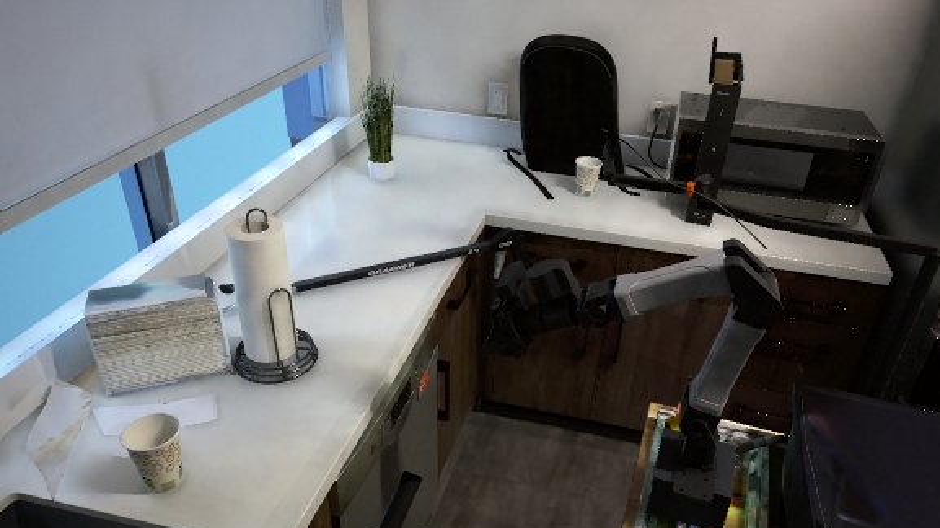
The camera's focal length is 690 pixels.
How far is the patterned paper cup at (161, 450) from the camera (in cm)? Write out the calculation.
Physical size ≈ 13.0 cm
Endpoints: (141, 417), (180, 483)
Size in pixels = √((180 − 141)² + (483 − 417)²) = 77 px
Depth = focal length × physical size ÷ size in pixels = 690 × 13.0 ÷ 77 = 116.5 cm
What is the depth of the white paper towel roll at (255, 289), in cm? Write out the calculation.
Physical size ≈ 10.2 cm
Endpoints: (234, 293), (289, 284)
Size in pixels = √((289 − 234)² + (293 − 284)²) = 56 px
Depth = focal length × physical size ÷ size in pixels = 690 × 10.2 ÷ 56 = 125.7 cm
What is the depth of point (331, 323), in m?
1.61
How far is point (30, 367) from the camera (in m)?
1.29
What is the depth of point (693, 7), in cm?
229.7
